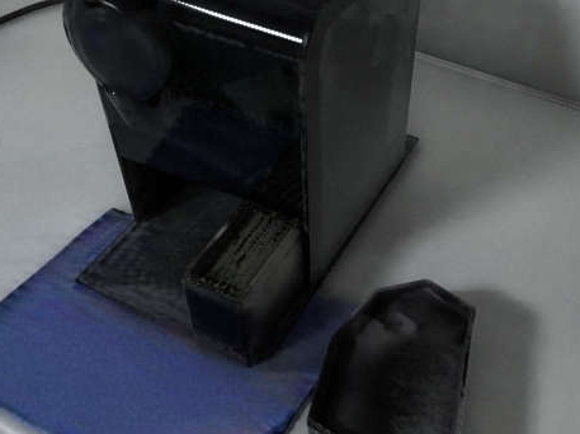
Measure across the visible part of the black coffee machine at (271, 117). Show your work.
True size: about 25.8 cm
Endpoints: (104, 109), (407, 125)
Size in the image = sqrt((407 - 104)^2 + (125 - 109)^2) = 303 px
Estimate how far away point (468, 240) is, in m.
0.661
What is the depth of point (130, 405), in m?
0.526
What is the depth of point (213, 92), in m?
0.489
